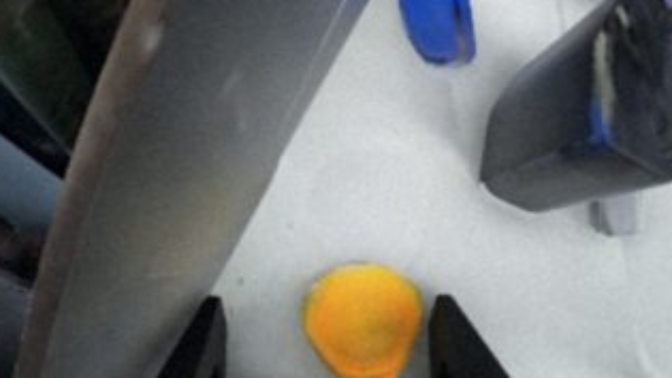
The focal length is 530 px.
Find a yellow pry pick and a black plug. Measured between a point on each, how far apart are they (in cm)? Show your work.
Yellow pry pick: pixel (363, 342), depth ≈ 12.1 cm
Black plug: pixel (568, 142), depth ≈ 8.7 cm
Offset in the image plane ≈ 5.8 cm
Depth offset = 12.1 − 8.7 = 3.4 cm
Straight-line distance = √(offset in the image plane² + depth offset²) = √(5.8² + 3.4²) = 6.7 cm
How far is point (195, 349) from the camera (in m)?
0.096
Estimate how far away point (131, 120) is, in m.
0.038
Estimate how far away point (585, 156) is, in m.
0.084
